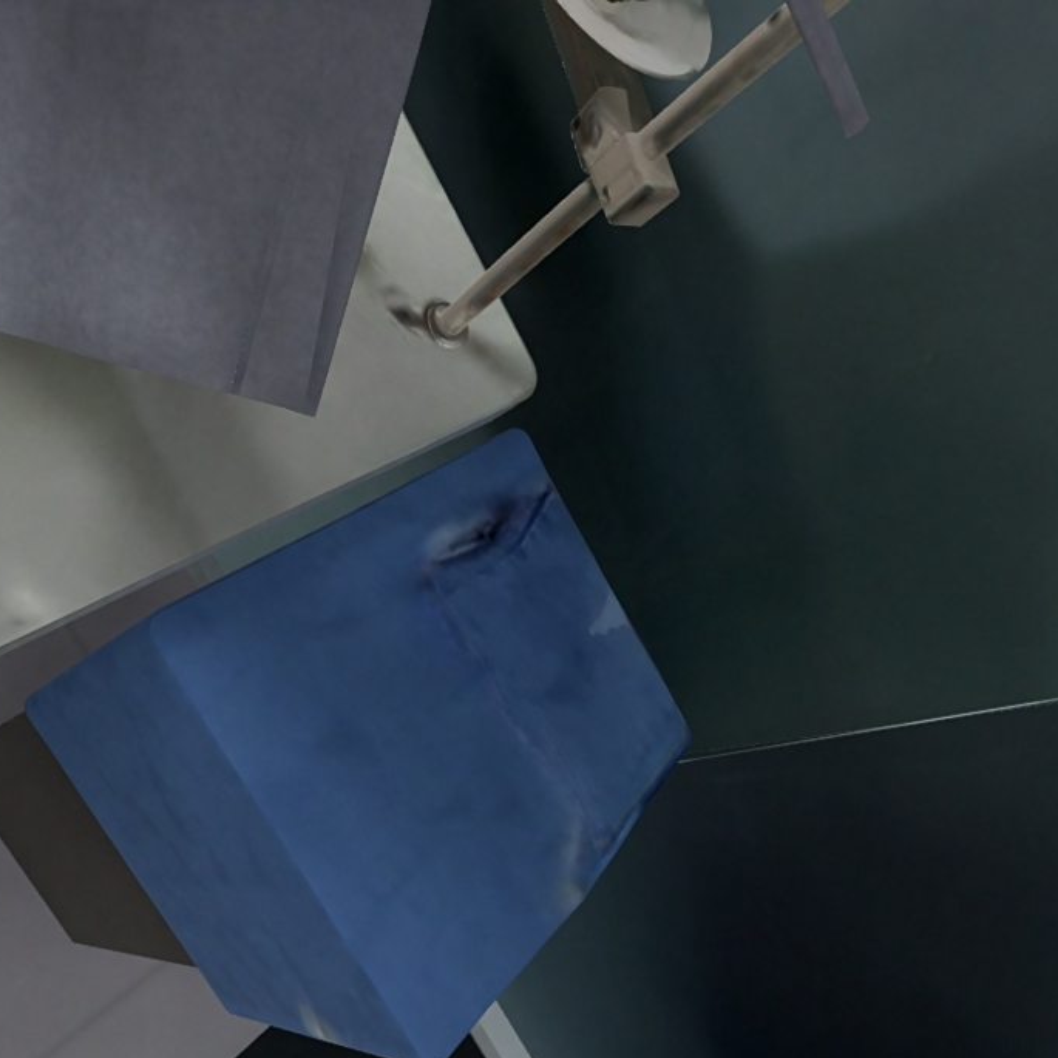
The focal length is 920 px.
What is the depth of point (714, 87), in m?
0.40
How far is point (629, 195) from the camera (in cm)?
43.6
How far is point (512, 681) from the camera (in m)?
0.60
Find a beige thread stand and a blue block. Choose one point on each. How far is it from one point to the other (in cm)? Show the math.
Beige thread stand: at (606, 54), depth ≈ 44.0 cm
Blue block: at (263, 782), depth ≈ 47.6 cm
Difference across the image ≈ 39.8 cm
Depth difference = 47.6 - 44.0 = 3.6 cm
Total distance = √(difference across the image² + depth difference²) = √(39.8² + 3.6²) = 40.0 cm
